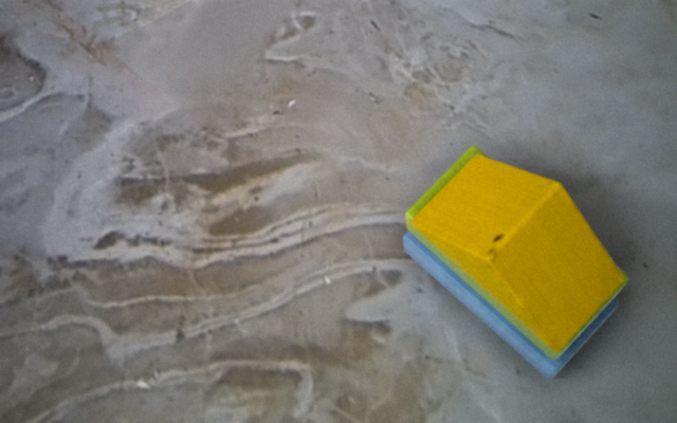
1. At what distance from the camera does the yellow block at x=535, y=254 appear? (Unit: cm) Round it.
26 centimeters
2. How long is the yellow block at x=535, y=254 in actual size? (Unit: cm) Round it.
5 centimeters
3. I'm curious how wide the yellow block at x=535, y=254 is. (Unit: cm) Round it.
4 centimeters
